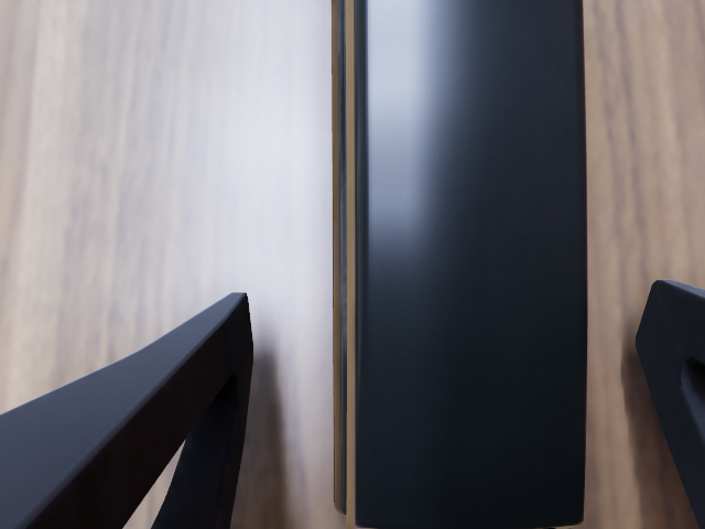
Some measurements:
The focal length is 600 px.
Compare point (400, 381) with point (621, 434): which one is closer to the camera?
point (400, 381)
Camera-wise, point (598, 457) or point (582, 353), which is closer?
point (582, 353)
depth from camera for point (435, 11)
7.5 cm
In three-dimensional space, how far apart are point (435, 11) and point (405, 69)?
0.8 cm
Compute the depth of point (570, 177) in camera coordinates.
7.6 cm
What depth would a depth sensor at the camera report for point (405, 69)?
7.5 cm
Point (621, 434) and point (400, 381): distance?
6.4 cm
